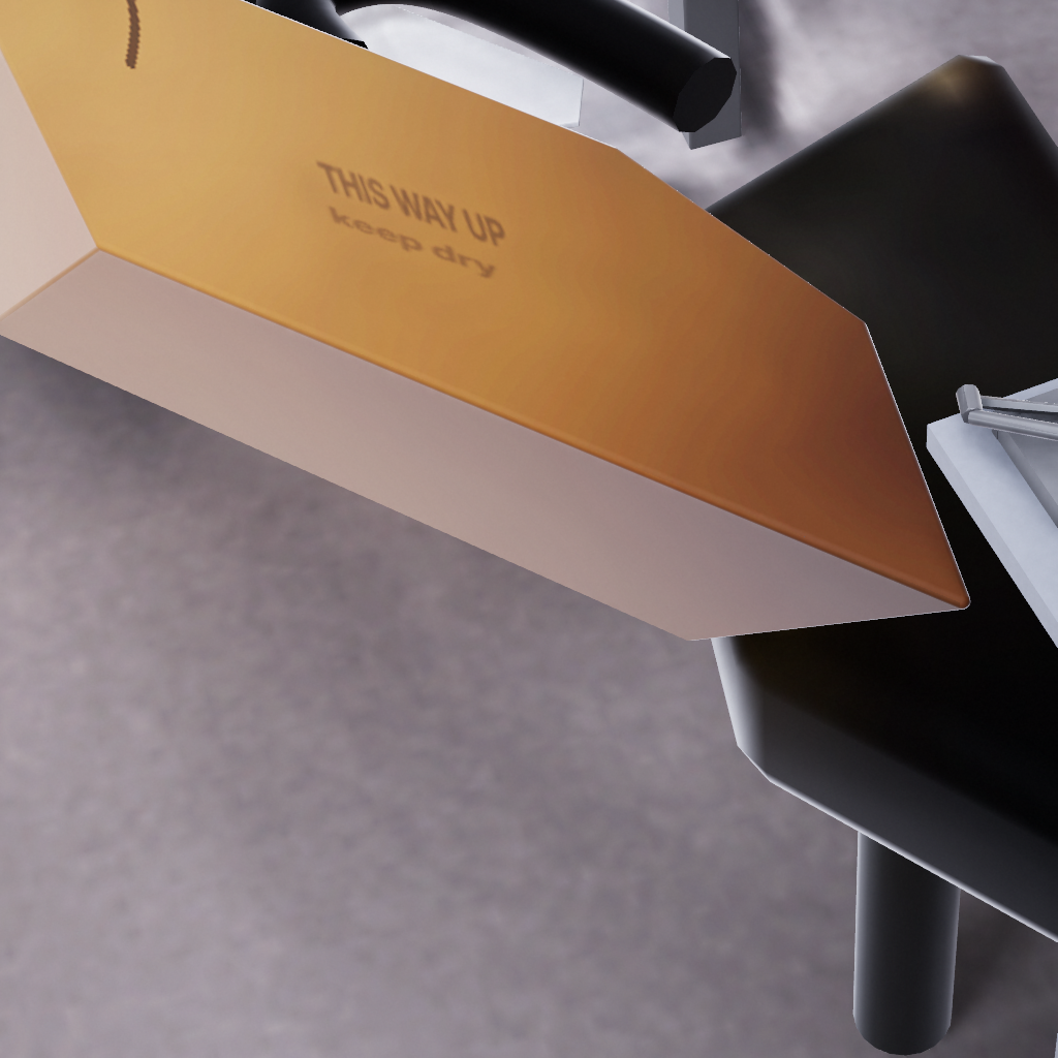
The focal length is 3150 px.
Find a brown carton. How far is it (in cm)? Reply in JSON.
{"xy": [347, 238], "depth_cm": 127.7}
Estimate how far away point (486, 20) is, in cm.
145.9
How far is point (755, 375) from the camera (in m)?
1.21
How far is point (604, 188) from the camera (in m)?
1.29
